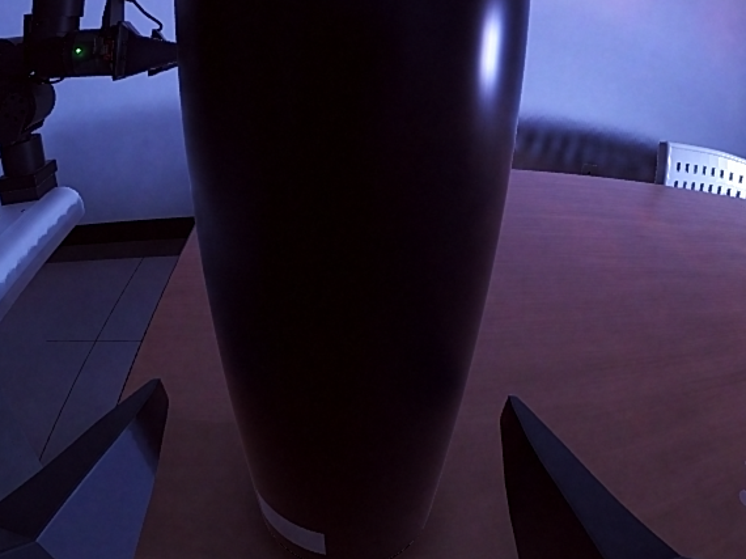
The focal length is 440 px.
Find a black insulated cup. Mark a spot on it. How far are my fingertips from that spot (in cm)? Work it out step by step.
Where the fingertips would meet: pixel (337, 411), depth ≈ 11.0 cm
Black insulated cup: pixel (398, 72), depth ≈ 5.1 cm
Forward = object depth - fingertip depth = 5.1 - 11.0 = -5.9 cm
Right of the fingertips ≈ 1.0 cm
Down from the fingertips ≈ -5.8 cm
Distance = √(forward² + right² + down²) = √((-5.9)² + 1.0² + (-5.8)²) = 8.3 cm
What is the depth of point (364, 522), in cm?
11.1
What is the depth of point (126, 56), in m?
0.36
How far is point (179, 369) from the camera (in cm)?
21.4
